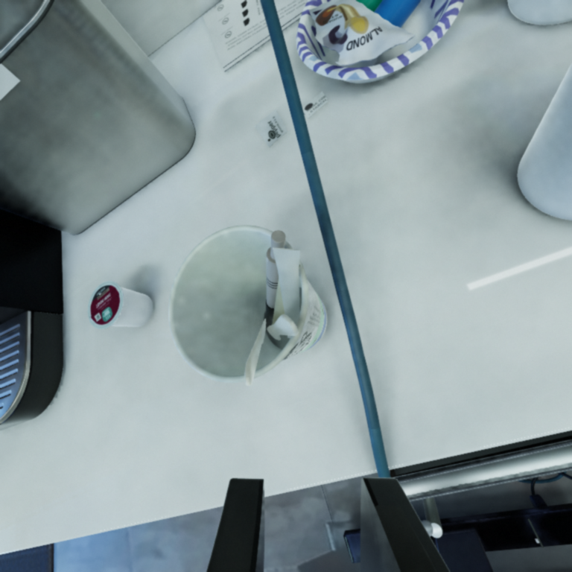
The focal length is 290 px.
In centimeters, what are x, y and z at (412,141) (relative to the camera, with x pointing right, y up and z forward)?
(11.5, 13.2, 26.0)

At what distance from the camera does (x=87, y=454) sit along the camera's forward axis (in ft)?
1.039

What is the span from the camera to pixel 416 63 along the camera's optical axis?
27.5 centimetres

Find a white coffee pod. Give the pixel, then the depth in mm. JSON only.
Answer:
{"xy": [121, 310], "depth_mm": 283}

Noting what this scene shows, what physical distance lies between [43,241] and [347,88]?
430mm

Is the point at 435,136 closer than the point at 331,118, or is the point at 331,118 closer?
the point at 435,136

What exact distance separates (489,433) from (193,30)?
583 millimetres

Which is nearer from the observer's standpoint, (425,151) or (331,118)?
(425,151)

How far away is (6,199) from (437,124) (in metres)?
0.454

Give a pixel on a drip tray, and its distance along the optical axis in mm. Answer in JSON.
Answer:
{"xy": [48, 339], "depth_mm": 351}

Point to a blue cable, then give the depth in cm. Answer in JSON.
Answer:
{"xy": [375, 423], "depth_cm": 19.1}

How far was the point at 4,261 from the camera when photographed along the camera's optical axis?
337 mm

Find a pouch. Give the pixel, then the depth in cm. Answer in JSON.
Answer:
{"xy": [338, 27], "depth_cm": 26.5}

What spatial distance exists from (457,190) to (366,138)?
100 millimetres

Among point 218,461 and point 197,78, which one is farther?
point 197,78

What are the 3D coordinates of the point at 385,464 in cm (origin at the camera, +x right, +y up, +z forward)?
(6.7, -12.1, 19.3)

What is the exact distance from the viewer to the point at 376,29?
9.71 inches

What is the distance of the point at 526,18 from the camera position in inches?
9.53

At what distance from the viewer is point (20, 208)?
333 millimetres

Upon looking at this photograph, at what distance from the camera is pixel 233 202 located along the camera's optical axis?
318 millimetres

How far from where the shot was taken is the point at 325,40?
0.892ft
